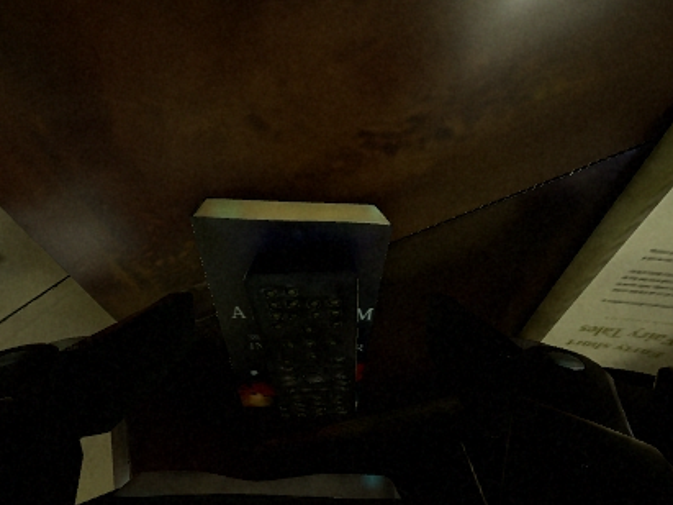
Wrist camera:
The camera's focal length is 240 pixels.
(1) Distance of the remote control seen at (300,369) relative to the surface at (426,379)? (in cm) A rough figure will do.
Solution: 17 cm
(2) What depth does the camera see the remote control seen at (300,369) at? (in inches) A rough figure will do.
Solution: 6 in
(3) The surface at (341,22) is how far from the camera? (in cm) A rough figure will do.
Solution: 12 cm
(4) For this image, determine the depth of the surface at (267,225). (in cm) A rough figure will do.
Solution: 13 cm
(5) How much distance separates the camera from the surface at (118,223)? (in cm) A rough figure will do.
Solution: 17 cm
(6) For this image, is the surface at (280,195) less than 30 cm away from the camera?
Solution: yes
